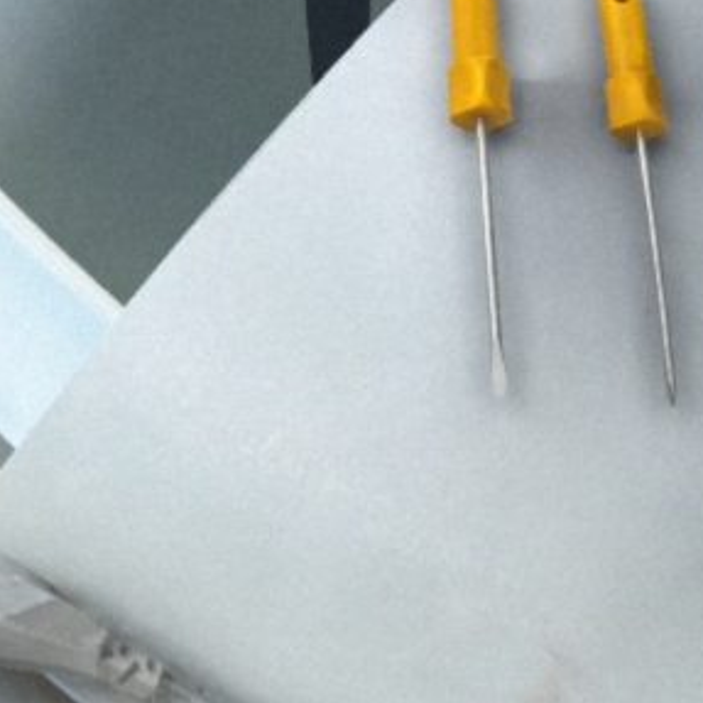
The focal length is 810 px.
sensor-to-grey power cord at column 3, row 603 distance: 192 mm
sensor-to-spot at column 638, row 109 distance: 210 mm
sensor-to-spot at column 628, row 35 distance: 214 mm
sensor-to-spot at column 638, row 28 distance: 214 mm
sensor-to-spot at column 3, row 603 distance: 192 mm
